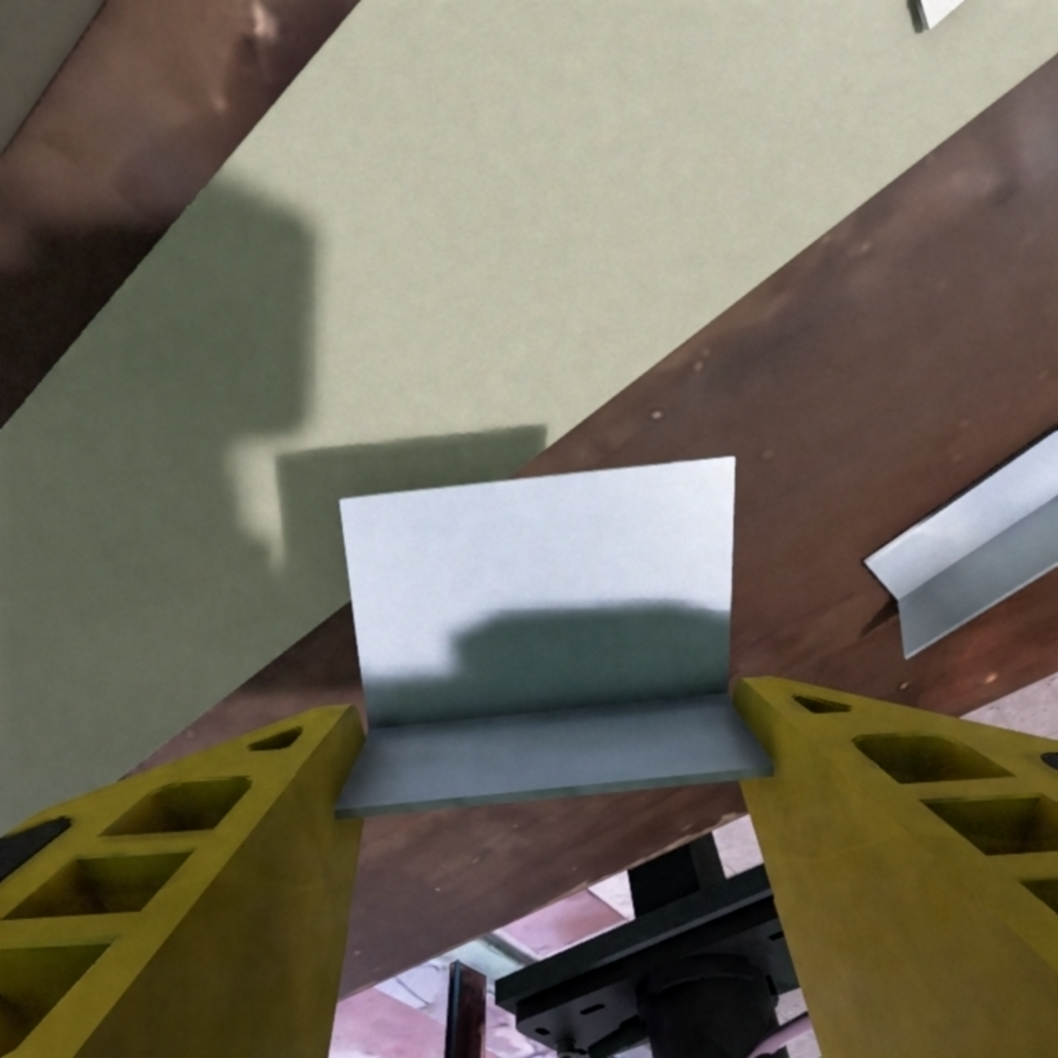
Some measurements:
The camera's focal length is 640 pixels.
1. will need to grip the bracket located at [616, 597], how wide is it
Side to side, the width of the bracket located at [616, 597] is about 5.5 centimeters.
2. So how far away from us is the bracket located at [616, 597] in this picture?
The bracket located at [616, 597] is at a depth of 9.4 centimeters.
